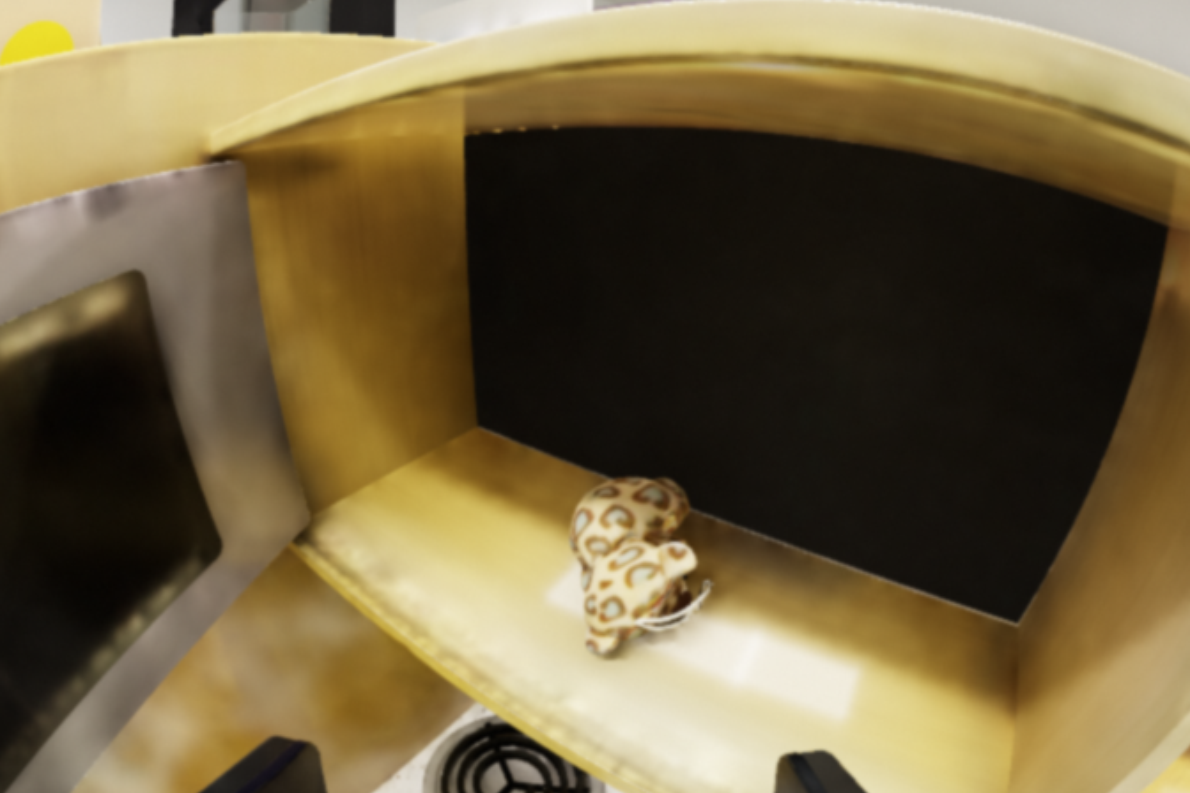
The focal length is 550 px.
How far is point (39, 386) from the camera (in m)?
0.094
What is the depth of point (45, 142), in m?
0.098
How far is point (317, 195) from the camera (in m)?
0.198
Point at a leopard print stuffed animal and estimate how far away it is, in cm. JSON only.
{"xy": [643, 572], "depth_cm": 17.2}
